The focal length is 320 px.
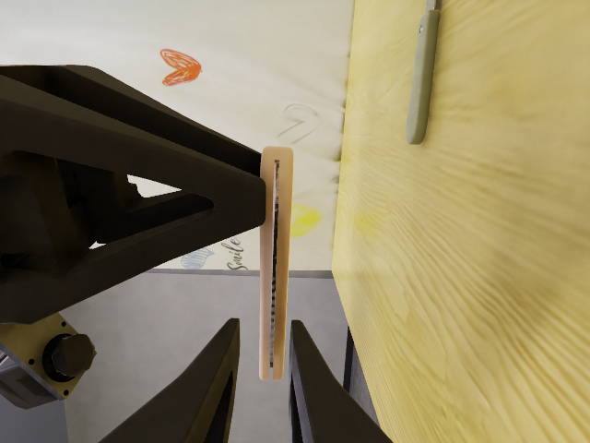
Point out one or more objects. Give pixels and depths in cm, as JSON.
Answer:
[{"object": "pink folding knife", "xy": [280, 201], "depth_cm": 10.0}]

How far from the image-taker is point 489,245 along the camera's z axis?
0.590 feet

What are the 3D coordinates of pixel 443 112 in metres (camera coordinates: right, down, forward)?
(0.110, -0.080, 0.237)

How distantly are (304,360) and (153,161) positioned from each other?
63 mm

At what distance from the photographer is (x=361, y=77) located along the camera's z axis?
50.7 centimetres

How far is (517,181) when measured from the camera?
0.160m

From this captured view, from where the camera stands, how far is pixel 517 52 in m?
0.163

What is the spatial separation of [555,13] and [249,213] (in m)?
0.161

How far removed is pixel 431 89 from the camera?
259mm

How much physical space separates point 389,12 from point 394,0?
0.016m

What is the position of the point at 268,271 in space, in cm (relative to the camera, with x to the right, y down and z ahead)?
(-0.9, 1.8, 11.4)

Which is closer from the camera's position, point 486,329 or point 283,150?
point 283,150

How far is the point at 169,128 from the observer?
0.113 metres

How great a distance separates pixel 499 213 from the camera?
172mm

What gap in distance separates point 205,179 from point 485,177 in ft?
0.543

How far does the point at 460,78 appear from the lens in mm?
216

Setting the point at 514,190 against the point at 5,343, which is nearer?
the point at 5,343

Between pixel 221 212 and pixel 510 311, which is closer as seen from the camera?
pixel 221 212
